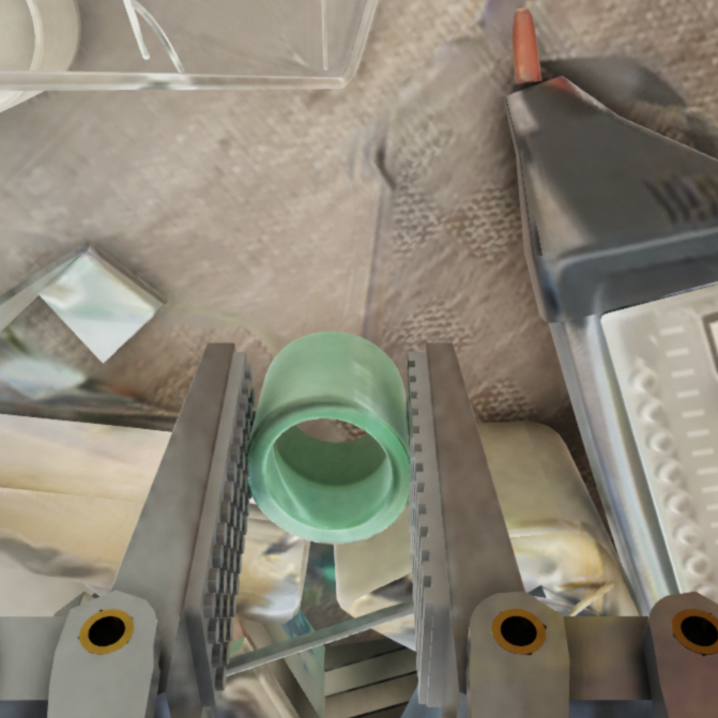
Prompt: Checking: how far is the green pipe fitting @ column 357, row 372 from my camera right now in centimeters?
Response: 16cm

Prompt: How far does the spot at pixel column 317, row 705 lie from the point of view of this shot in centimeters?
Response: 24cm

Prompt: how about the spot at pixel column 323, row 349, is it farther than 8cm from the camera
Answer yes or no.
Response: yes

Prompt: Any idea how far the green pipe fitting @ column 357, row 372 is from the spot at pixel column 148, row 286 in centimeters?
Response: 8cm

